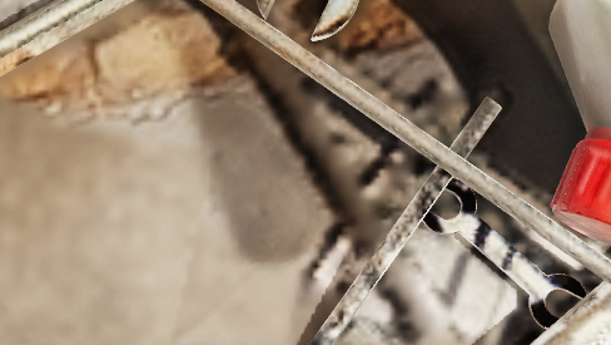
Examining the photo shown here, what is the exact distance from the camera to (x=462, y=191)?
1.353 feet

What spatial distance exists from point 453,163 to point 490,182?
1.2 centimetres

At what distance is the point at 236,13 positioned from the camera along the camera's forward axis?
408 millimetres

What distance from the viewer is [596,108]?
0.38 meters

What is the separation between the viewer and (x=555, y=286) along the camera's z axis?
0.41m

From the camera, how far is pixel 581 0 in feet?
1.22

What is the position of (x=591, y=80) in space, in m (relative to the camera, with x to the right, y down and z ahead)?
(0.081, -0.026, 0.378)

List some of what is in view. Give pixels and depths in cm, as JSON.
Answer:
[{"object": "small spanner", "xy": [518, 272], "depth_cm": 40.9}]

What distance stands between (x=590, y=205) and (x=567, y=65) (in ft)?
0.17

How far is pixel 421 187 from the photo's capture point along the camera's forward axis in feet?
1.33

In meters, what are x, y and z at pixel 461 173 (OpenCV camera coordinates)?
(0.046, 0.000, 0.397)

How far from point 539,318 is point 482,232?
3.1 centimetres

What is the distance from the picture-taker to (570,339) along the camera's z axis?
1.279 feet

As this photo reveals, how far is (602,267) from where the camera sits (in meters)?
0.39
